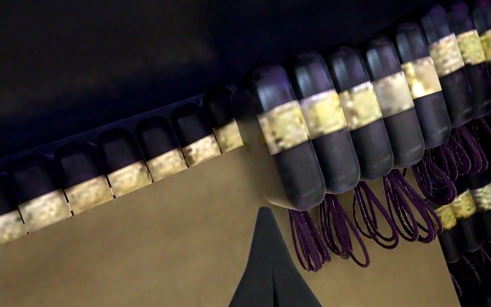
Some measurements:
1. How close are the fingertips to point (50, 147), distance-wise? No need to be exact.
18 cm
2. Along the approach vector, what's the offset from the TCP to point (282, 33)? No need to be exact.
9 cm
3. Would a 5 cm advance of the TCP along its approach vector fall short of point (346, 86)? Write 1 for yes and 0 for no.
1
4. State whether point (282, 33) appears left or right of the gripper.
right
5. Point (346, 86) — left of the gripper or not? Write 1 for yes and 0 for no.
0
